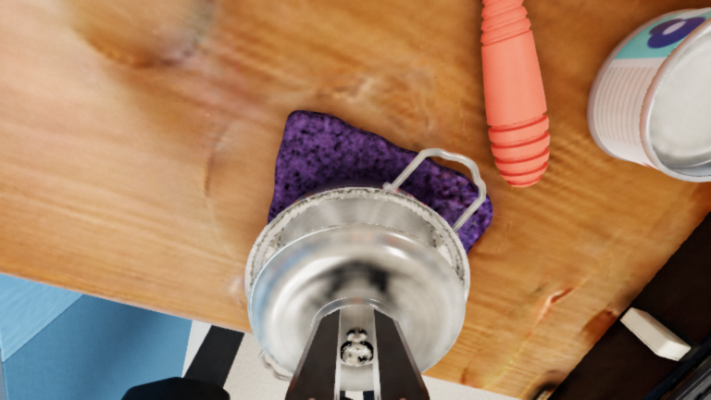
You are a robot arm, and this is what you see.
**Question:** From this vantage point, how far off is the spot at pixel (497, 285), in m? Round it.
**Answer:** 0.19 m

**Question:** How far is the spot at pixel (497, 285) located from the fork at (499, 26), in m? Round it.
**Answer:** 0.14 m

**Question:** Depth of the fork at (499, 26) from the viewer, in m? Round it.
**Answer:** 0.12 m

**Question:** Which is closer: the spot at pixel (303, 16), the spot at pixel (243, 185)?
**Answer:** The spot at pixel (303, 16)

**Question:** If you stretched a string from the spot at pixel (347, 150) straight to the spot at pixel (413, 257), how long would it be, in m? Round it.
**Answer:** 0.06 m

